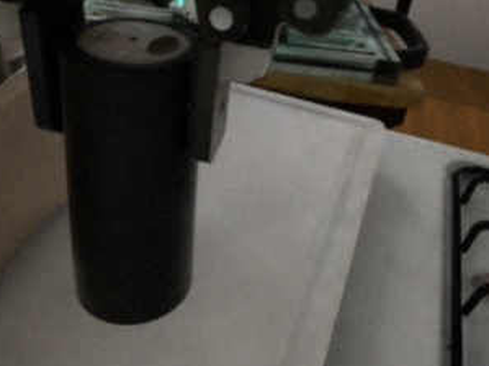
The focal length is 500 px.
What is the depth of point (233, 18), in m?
0.113
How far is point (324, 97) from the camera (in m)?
0.753
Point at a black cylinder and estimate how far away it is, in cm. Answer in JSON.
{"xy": [144, 62], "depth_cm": 12.3}
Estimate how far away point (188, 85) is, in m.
0.129
